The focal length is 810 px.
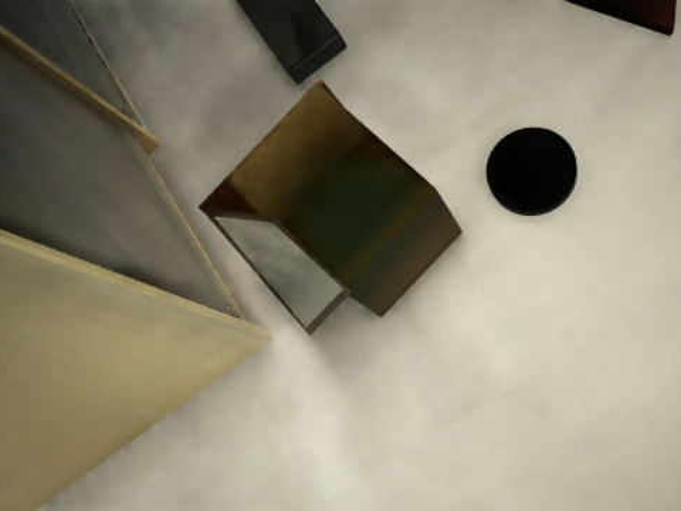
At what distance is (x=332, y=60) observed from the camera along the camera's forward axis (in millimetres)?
875

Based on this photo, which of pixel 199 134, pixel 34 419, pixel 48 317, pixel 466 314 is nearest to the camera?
pixel 48 317

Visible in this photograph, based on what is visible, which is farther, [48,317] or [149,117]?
[149,117]

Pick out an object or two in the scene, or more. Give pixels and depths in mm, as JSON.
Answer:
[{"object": "carton", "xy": [352, 226], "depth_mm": 676}]

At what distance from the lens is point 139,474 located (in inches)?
32.89

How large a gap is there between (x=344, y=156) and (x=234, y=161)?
0.226 meters

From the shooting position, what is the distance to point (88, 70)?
86.6 cm

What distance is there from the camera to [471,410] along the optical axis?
750 millimetres

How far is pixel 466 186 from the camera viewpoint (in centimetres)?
79.9

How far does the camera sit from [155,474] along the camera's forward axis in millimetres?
830

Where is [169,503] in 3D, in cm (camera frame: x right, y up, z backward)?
(-17.4, -25.2, -81.9)

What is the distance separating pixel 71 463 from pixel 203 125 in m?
0.385

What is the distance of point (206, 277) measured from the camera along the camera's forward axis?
2.517ft

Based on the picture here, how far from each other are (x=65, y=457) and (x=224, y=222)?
288 millimetres

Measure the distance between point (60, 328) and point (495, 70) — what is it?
0.496 metres

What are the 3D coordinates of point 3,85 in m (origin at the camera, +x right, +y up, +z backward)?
(-0.259, 0.130, -0.619)

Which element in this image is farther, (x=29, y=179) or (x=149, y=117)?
(x=149, y=117)

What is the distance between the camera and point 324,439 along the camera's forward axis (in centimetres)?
78.5
